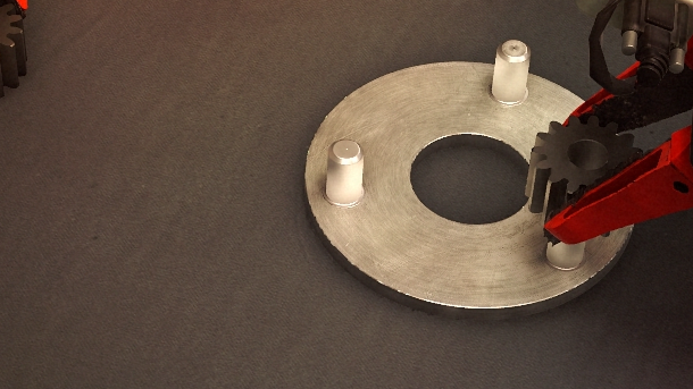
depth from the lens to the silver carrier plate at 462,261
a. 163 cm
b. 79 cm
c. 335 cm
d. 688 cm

b

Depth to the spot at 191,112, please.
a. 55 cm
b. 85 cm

b

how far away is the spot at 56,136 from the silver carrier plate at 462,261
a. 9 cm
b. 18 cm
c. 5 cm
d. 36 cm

b

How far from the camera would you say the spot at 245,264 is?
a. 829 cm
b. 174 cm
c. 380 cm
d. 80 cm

d

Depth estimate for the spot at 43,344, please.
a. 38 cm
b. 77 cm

b

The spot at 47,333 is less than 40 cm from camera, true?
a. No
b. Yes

a

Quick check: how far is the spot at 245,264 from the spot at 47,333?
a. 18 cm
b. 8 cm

b

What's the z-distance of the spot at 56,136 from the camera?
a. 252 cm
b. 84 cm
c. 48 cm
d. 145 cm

b

